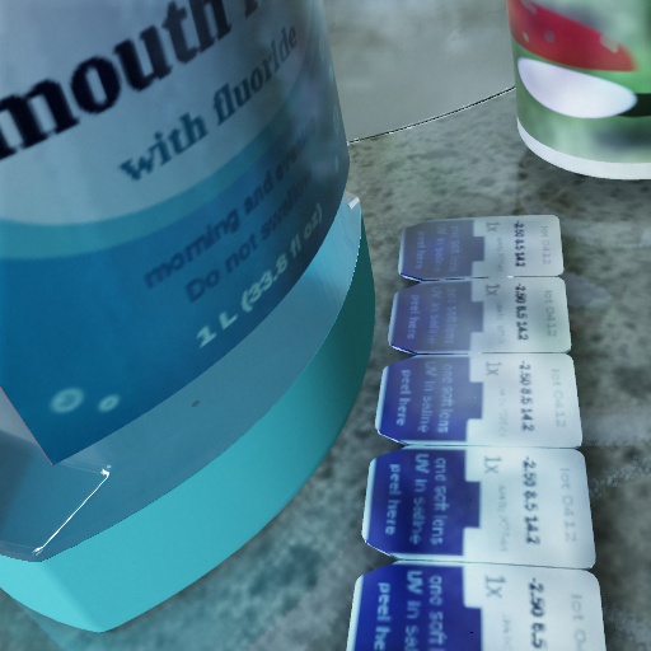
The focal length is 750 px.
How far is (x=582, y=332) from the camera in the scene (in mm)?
202

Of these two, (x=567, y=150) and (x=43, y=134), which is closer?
(x=43, y=134)

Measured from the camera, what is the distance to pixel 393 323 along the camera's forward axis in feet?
0.683

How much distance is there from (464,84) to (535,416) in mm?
456

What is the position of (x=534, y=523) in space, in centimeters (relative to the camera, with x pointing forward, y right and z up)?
(15.7, 4.4, -4.2)

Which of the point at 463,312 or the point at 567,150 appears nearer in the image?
the point at 463,312

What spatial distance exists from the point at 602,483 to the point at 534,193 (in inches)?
4.50

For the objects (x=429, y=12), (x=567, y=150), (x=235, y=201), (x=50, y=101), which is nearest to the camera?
(x=50, y=101)

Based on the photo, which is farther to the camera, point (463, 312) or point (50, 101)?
point (463, 312)

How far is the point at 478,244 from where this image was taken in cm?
22.5

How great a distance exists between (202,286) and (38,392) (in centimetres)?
3.1

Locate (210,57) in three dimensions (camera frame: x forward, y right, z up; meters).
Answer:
(0.109, -0.017, 0.039)

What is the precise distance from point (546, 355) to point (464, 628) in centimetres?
7.5

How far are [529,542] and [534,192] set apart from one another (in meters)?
0.134

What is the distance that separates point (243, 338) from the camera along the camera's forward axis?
139 millimetres

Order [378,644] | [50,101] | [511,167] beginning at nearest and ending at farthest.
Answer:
[50,101]
[378,644]
[511,167]

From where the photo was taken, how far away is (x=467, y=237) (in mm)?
229

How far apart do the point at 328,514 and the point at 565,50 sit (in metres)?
0.143

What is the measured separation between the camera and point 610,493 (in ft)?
0.545

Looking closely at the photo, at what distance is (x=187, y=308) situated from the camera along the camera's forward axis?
0.412ft

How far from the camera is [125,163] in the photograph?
10.5 centimetres

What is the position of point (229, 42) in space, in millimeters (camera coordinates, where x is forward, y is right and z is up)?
(112, -14, 42)

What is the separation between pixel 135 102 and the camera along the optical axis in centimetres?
10.2
